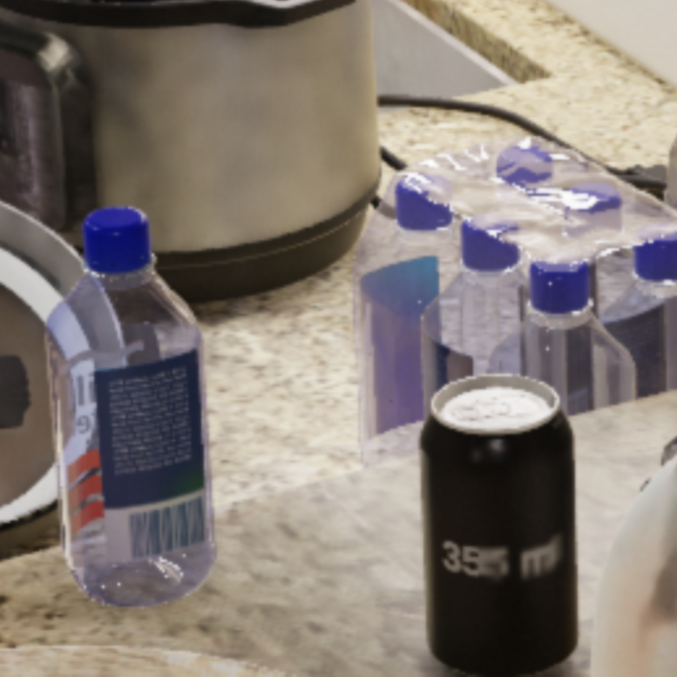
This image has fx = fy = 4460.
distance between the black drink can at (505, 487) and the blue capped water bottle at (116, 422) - 0.2 m
